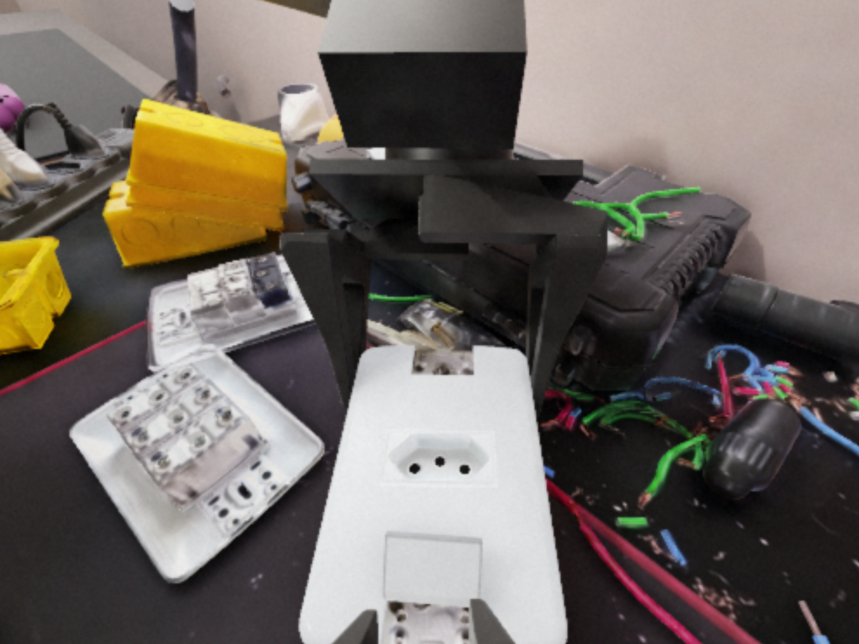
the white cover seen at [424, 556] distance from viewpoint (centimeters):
11.7
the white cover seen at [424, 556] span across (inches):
1.1
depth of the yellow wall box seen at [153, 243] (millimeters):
327
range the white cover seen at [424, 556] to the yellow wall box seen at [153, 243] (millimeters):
333
